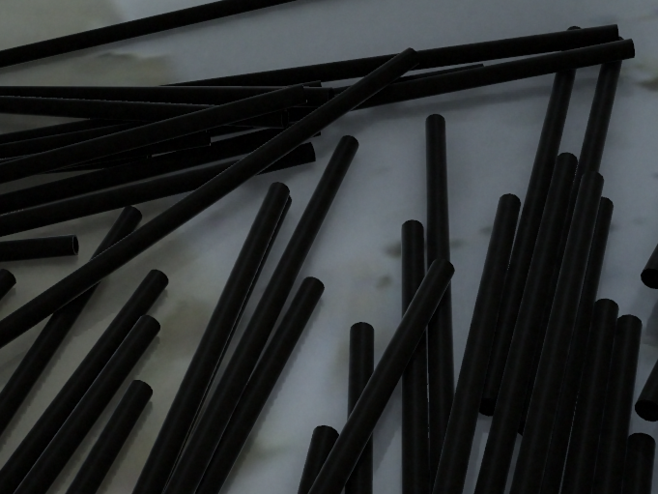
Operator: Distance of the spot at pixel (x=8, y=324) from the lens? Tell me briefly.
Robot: In camera coordinates, the spot at pixel (x=8, y=324) has a depth of 8.6 in.
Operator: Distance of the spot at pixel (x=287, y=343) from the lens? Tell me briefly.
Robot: In camera coordinates, the spot at pixel (x=287, y=343) has a depth of 8.3 in.
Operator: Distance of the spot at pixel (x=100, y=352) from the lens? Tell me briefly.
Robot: In camera coordinates, the spot at pixel (x=100, y=352) has a depth of 8.4 in.
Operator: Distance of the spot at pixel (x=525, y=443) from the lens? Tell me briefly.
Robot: In camera coordinates, the spot at pixel (x=525, y=443) has a depth of 7.1 in.
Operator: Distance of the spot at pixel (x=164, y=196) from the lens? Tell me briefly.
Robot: In camera coordinates, the spot at pixel (x=164, y=196) has a depth of 9.8 in.
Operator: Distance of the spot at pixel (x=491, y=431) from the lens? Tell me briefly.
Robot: In camera coordinates, the spot at pixel (x=491, y=431) has a depth of 7.3 in.
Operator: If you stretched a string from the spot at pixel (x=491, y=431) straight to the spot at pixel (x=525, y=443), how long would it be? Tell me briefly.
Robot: Between the spot at pixel (x=491, y=431) and the spot at pixel (x=525, y=443), the distance is 0.3 in.
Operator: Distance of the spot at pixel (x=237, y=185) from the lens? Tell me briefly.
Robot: From where the picture was taken, the spot at pixel (x=237, y=185) is about 9.5 in away.
